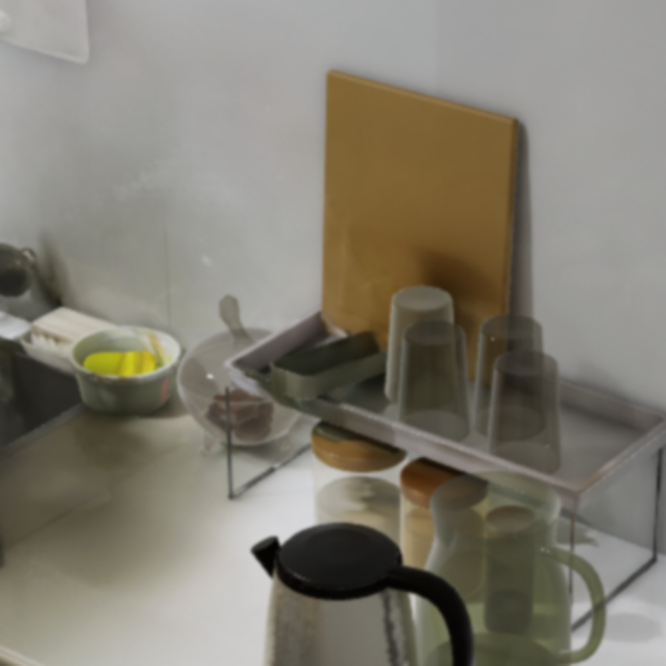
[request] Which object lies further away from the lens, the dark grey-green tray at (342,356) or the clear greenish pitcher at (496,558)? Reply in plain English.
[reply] In terms of distance to the camera, between the dark grey-green tray at (342,356) and the clear greenish pitcher at (496,558) the larger belongs to the dark grey-green tray.
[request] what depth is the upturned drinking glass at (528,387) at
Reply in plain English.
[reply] The distance from the camera to the upturned drinking glass at (528,387) is 2.37 m.
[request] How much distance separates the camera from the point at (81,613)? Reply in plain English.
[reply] In camera coordinates, the point at (81,613) has a depth of 2.47 m.
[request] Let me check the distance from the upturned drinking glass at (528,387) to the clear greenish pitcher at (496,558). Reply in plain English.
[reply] Measured in 3D, the distance from the upturned drinking glass at (528,387) to the clear greenish pitcher at (496,558) is 0.23 m.
